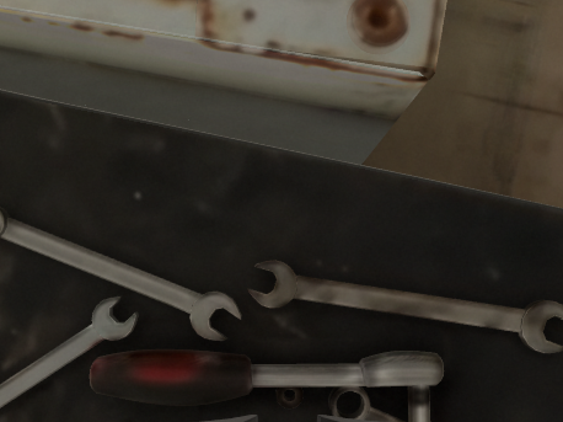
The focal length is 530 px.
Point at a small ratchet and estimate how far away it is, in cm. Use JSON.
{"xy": [127, 374], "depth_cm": 20.6}
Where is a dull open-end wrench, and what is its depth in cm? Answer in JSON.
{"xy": [534, 315], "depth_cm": 22.3}
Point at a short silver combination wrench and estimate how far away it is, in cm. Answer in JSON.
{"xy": [96, 330], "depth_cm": 22.4}
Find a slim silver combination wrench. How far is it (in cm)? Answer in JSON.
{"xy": [51, 242], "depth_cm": 22.5}
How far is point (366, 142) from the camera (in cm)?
34.5
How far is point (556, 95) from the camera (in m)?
1.03
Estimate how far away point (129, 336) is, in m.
0.23
